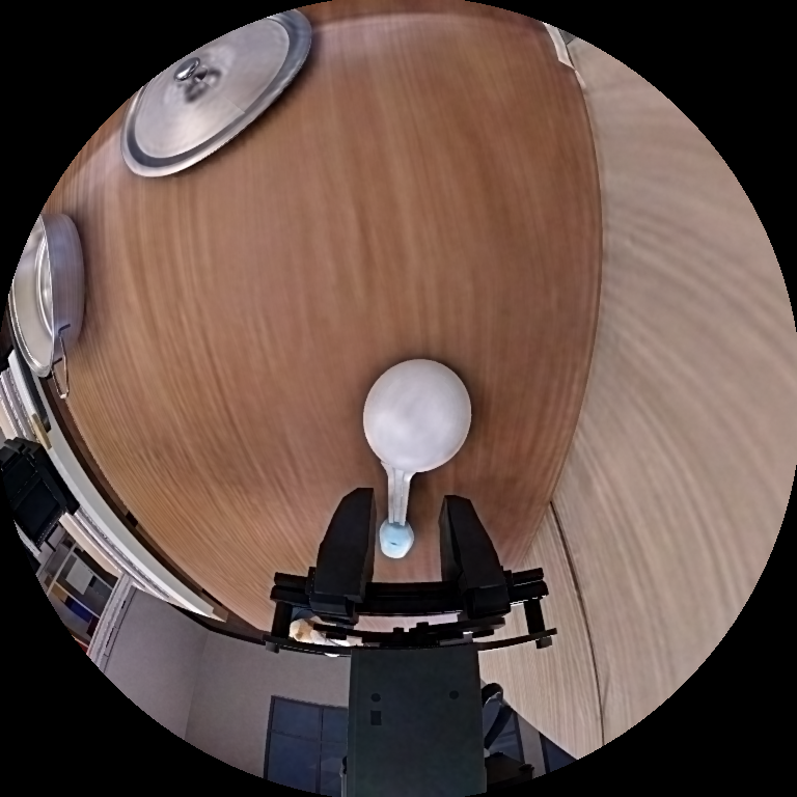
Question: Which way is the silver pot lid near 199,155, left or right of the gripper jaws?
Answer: My answer: left.

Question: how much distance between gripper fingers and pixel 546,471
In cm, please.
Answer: Around 8.0 centimeters to pixel 546,471.

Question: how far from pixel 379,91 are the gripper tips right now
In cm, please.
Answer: Looks like 16.5 centimeters.

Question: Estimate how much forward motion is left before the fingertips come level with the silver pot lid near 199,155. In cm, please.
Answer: 3.1 centimeters forward.

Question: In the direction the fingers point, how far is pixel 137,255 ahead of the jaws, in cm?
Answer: 3.1 centimeters forward.

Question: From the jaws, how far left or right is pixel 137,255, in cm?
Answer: Roughly 12.1 centimeters to the left for pixel 137,255.

